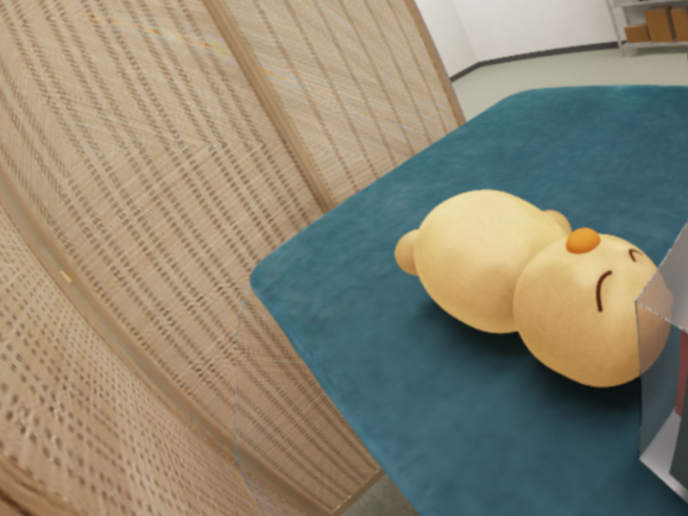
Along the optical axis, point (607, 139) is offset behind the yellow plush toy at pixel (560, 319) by 24.7 centimetres.
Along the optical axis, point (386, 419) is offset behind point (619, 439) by 9.6 centimetres.
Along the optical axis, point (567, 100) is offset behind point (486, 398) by 35.3 centimetres.
